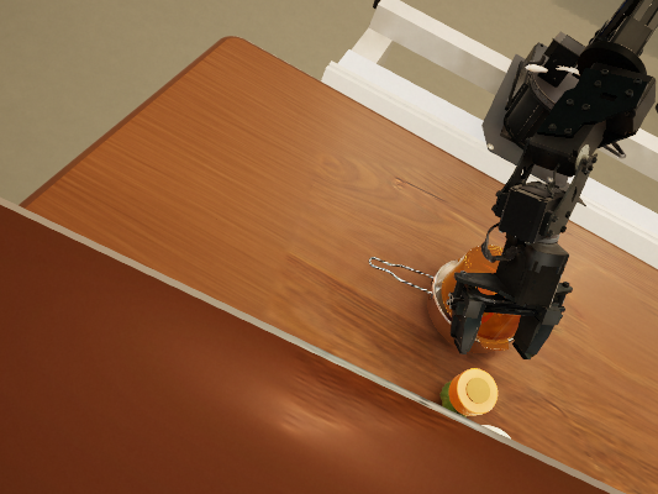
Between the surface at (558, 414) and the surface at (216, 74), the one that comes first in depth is the surface at (558, 414).
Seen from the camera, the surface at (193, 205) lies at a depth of 64.4 centimetres.
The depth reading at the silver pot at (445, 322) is 62.3 centimetres.
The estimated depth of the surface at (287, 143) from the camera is 73.8 centimetres.
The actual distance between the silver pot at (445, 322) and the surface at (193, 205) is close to 25.9 centimetres.
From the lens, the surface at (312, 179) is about 71.6 centimetres away.
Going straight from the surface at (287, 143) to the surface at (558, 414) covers 38.7 centimetres.
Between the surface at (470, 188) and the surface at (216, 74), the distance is 31.9 centimetres.
